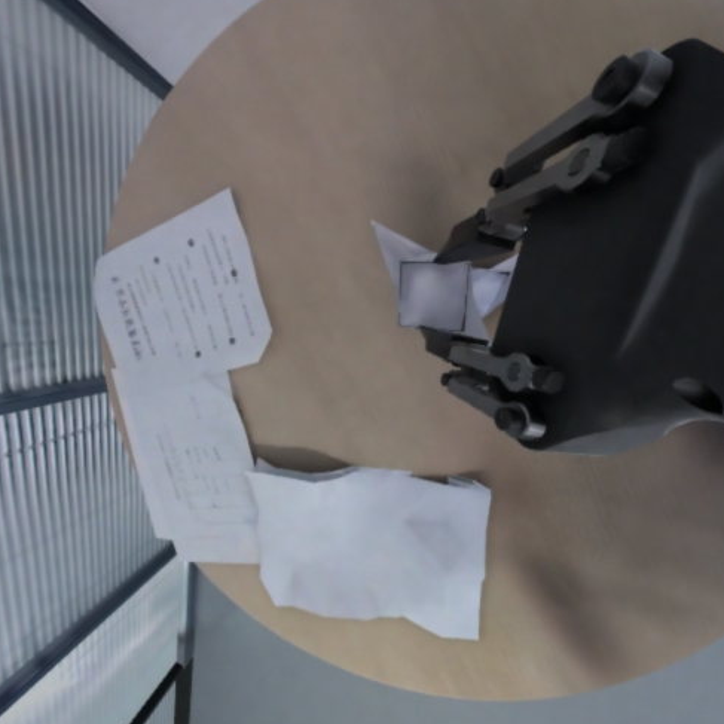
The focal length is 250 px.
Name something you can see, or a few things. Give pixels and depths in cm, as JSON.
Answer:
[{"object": "creased sheet", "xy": [362, 562], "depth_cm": 32.4}, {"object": "white printed instruction sheet", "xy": [186, 318], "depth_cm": 34.0}]

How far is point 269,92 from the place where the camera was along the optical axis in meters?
0.262

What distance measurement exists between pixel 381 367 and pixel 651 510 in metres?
0.286

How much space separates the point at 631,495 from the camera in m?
0.230

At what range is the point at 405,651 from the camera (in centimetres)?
33.0

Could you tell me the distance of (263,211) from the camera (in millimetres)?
286

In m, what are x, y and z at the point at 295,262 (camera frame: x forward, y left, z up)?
(0.285, 0.076, 0.115)

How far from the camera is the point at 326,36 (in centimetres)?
23.9

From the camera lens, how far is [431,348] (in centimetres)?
13.7

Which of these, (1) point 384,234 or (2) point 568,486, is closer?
(1) point 384,234

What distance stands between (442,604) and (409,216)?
1.397 feet

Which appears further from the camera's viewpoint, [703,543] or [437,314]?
[703,543]

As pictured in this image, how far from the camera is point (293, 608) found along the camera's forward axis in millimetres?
373

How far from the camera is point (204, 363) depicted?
1.114 feet

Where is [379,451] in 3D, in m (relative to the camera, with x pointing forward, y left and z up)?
(0.294, -0.022, -0.105)

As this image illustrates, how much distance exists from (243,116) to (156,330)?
0.953 ft

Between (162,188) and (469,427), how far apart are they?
47.3 cm

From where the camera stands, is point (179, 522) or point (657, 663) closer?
point (657, 663)
